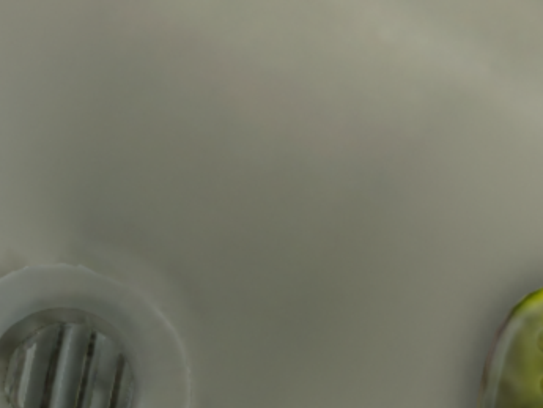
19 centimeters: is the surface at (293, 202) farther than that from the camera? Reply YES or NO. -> YES
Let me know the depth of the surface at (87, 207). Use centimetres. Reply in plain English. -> In camera coordinates, the surface at (87, 207) has a depth of 26.6 centimeters.
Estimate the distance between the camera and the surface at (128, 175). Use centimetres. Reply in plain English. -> From the viewpoint of this photo, the surface at (128, 175) is 26.7 centimeters away.
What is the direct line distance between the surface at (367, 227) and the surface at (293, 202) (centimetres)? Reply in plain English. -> The distance of the surface at (367, 227) from the surface at (293, 202) is about 1.8 centimeters.
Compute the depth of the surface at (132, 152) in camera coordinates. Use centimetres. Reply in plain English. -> From the lens, the surface at (132, 152) is about 26.7 centimeters away.
